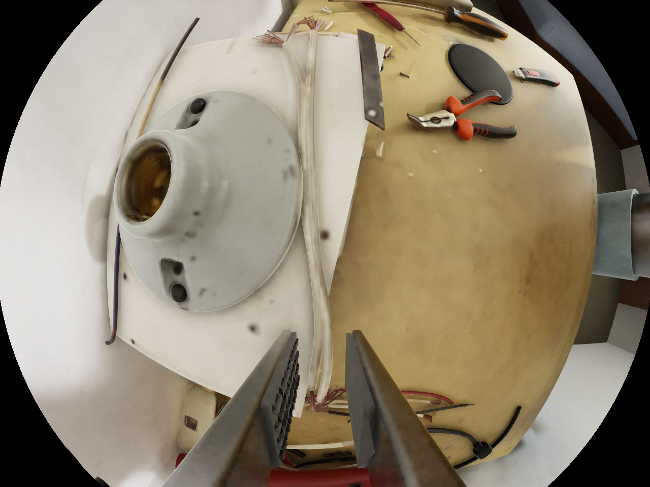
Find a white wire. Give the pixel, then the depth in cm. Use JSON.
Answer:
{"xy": [311, 236], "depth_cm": 9.3}

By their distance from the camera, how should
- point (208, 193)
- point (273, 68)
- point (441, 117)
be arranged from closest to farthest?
point (208, 193) → point (273, 68) → point (441, 117)

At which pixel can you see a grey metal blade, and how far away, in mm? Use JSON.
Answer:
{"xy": [370, 113], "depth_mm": 94}

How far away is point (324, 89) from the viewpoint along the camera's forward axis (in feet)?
0.313

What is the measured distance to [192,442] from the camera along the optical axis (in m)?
0.174

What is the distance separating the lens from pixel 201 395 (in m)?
0.195

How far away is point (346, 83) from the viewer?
0.311 ft

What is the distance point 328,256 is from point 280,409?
6.4cm

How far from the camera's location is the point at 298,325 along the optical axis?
3.92 inches

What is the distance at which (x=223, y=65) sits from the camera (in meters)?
0.097

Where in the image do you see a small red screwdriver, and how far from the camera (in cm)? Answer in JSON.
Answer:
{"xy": [381, 12], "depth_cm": 18.1}

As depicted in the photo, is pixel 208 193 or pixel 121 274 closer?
pixel 208 193

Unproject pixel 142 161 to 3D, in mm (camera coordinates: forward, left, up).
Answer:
(67, 73, 33)

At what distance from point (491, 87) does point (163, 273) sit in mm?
374

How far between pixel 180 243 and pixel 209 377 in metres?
0.081

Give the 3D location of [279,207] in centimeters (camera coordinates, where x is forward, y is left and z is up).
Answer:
(8.6, 1.8, 1.4)

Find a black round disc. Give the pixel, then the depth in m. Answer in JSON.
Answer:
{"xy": [482, 70], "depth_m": 0.187}

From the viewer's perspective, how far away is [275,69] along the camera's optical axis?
0.096m

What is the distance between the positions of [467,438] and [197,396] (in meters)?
0.377

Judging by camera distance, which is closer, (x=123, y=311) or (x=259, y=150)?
(x=259, y=150)

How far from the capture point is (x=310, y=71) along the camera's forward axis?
3.56 inches

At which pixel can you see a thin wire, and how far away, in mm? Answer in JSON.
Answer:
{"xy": [148, 112], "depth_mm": 97}
